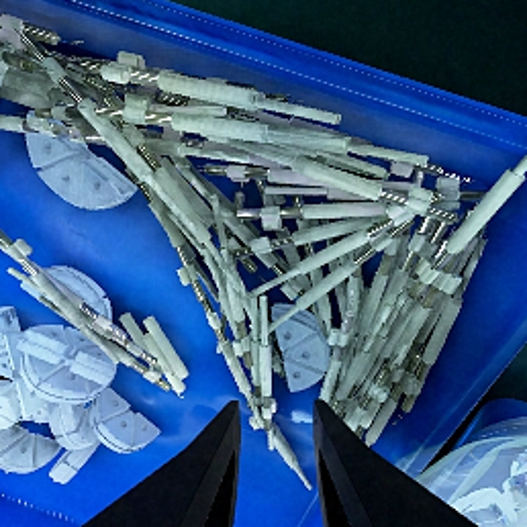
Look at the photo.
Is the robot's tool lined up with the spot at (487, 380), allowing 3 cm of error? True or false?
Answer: False
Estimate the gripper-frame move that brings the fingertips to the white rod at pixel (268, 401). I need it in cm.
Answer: 0.3 to the left, 2.0 down, 3.2 forward
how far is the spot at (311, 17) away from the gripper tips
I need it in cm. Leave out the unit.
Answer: 12.3
